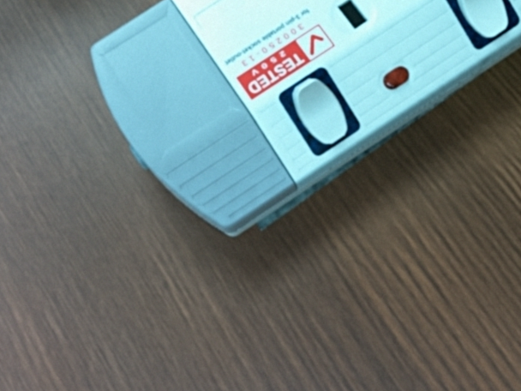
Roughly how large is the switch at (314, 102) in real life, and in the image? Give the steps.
Actual size ≈ 1.8 cm
Endpoints: (301, 83), (338, 139)
Size in pixels = √((338 - 301)² + (139 - 83)²) = 67 px
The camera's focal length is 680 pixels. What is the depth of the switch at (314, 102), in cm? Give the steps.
Distance from the camera = focal length · actual size / size in pixels = 680 · 1.8 / 67 = 18.3 cm
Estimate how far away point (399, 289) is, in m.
0.195
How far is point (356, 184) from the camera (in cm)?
20.3
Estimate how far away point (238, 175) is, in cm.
18.5
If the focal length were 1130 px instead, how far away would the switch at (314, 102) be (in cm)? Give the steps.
Distance from the camera = focal length · actual size / size in pixels = 1130 · 1.8 / 67 = 30.4 cm
